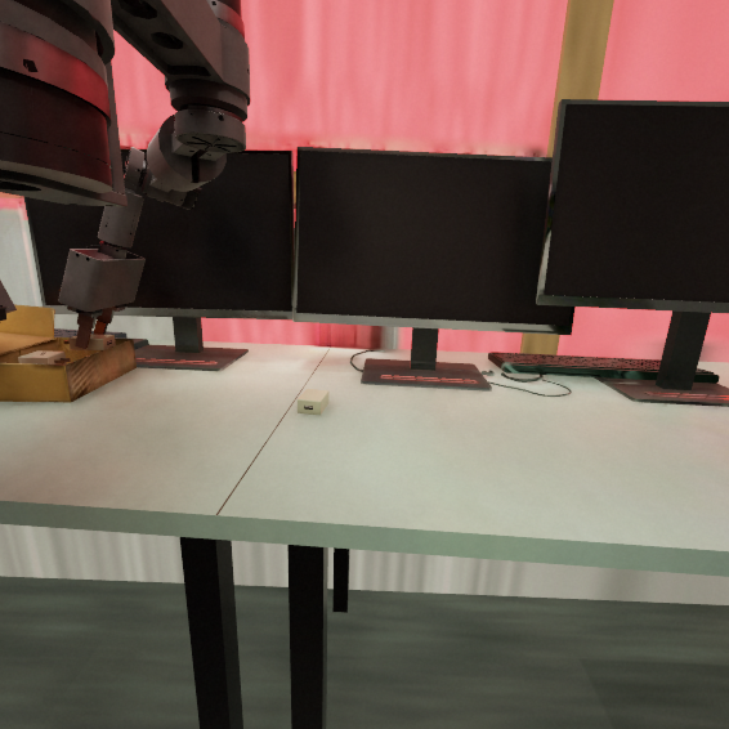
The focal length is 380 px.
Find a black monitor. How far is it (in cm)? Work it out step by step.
Pixel: (396, 258)
Opposite edges: (428, 387), (439, 153)
Span in pixels = sqrt((439 - 428)^2 + (387 - 153)^2) = 234 px
Physical span ≈ 40.0 cm
Depth = focal length * physical span / span in pixels = 380 * 40.0 / 234 = 65.0 cm
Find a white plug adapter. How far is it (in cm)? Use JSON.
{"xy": [316, 398], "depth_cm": 53.9}
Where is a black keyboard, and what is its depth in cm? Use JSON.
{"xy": [635, 372], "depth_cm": 72.5}
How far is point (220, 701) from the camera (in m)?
0.477
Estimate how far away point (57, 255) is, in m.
0.720
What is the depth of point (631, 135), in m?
0.538
